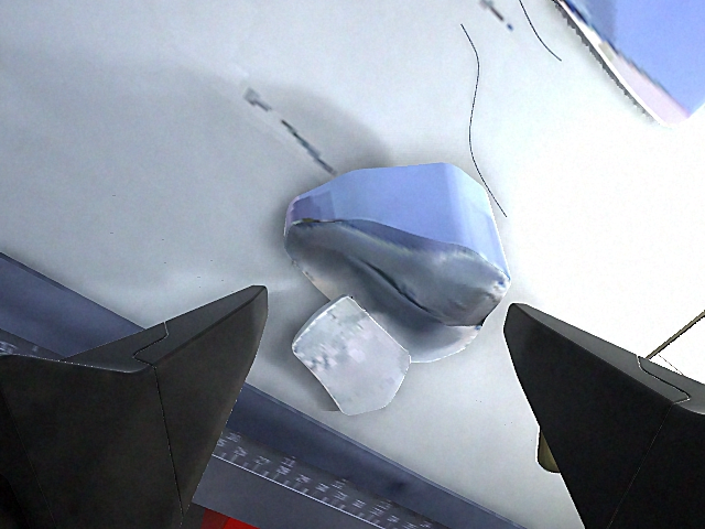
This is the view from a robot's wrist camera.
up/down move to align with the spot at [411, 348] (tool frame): down by 2.0 cm
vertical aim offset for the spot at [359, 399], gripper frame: down by 4.2 cm
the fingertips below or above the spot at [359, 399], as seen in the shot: above
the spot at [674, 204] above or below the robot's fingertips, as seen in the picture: above
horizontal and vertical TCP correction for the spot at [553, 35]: right by 4.0 cm; up by 7.4 cm
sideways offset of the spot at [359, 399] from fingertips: left by 0.8 cm
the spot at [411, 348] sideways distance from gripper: right by 1.0 cm
